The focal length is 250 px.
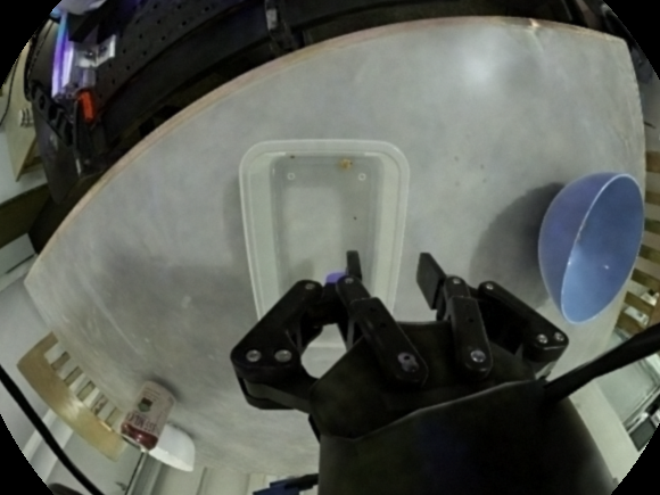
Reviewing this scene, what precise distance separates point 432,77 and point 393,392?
0.677 ft

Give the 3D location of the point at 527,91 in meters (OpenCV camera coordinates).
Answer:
(0.176, -0.141, 0.149)

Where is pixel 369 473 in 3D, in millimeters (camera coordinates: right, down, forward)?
(7, 40, 32)

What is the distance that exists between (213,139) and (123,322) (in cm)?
29.7

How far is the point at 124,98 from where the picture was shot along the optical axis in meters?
0.178

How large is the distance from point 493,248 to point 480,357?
7.29 inches

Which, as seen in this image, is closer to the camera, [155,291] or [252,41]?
[252,41]

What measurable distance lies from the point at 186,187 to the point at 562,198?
328 mm

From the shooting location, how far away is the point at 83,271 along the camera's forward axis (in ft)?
0.795

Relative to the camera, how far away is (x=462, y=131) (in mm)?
172

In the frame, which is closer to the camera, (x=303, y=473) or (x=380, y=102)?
(x=380, y=102)

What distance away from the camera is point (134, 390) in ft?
1.165

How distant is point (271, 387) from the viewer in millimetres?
73

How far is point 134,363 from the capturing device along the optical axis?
31.1cm

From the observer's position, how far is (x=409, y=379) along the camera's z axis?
6.3cm

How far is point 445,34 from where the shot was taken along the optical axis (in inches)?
5.48

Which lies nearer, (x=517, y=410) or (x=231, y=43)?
(x=517, y=410)
